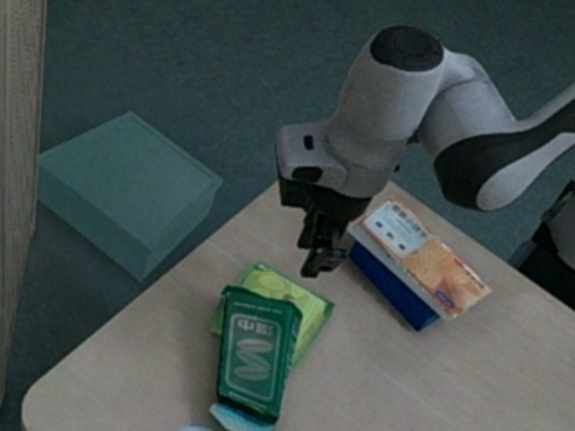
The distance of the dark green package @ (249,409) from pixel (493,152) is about 42.2 cm.
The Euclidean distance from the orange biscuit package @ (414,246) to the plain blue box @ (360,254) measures 8.2 cm.
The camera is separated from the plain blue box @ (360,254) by 114.8 cm.
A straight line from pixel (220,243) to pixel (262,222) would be 8.2 cm long.
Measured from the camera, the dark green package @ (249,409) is 91.5 cm away.
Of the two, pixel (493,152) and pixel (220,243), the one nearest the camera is pixel (493,152).
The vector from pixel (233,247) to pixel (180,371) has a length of 22.2 cm.
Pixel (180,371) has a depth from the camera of 96.7 cm.
